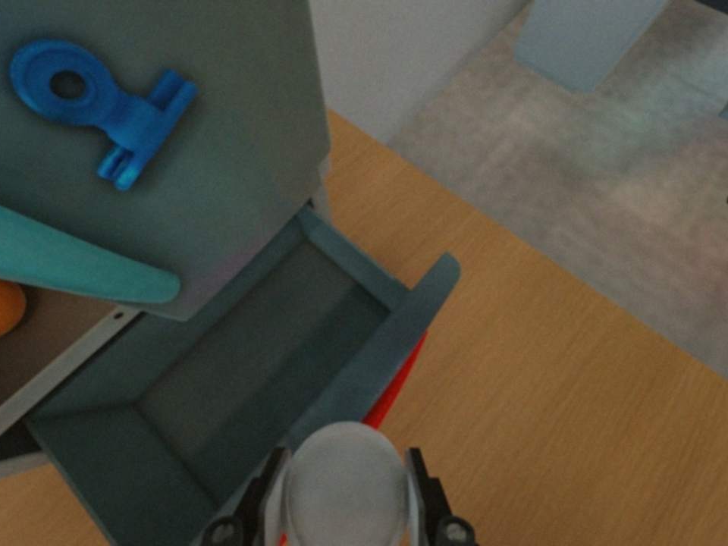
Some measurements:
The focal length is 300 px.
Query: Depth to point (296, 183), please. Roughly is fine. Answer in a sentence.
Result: The camera is separated from point (296, 183) by 0.23 m.
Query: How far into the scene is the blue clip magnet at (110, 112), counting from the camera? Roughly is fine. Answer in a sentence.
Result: From the viewpoint of this photo, the blue clip magnet at (110, 112) is 0.10 m away.
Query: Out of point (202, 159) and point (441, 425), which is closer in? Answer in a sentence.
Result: Of the two, point (202, 159) and point (441, 425), the one nearest the camera is point (202, 159).
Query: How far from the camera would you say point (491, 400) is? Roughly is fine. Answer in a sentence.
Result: The scene depth at point (491, 400) is 0.40 m.
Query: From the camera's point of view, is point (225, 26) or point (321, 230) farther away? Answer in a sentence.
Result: Checking point (321, 230) against point (225, 26), the farther from the camera turns out to be point (321, 230).
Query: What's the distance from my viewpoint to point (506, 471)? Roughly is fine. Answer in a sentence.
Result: The estimated depth of point (506, 471) from the camera is 0.37 m.
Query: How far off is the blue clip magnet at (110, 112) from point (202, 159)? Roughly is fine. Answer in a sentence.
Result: A string stretched from point (202, 159) to the blue clip magnet at (110, 112) would measure 0.05 m.
